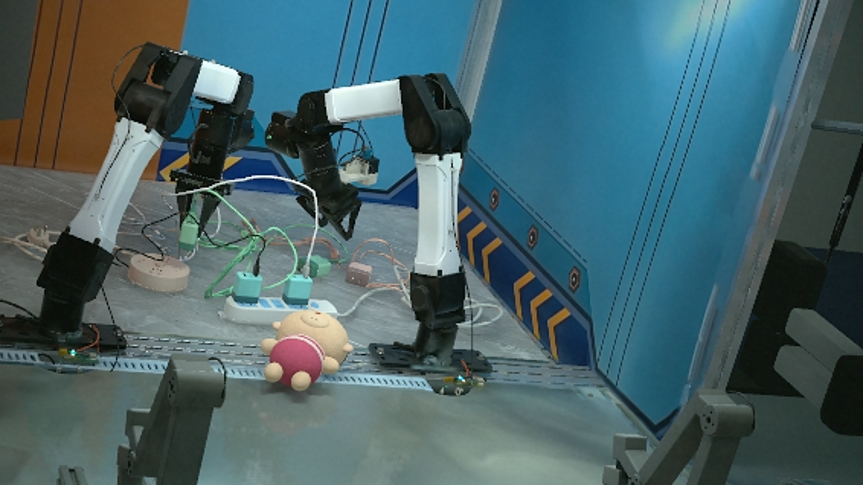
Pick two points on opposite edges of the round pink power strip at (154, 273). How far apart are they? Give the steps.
True size ≈ 9.9 cm
Edge pixels: (128, 273), (188, 273)
Size in pixels = 188 − 128 = 60 px
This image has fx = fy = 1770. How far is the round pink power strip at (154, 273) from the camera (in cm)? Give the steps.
Distance from the camera = focal length × true size ÷ size in pixels = 1770 × 9.9 ÷ 60 = 292.1 cm
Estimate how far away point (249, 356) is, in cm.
276.5
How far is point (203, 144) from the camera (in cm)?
288.0
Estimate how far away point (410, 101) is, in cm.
277.7
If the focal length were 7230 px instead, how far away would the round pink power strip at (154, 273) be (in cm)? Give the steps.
Distance from the camera = focal length × true size ÷ size in pixels = 7230 × 9.9 ÷ 60 = 1193.0 cm
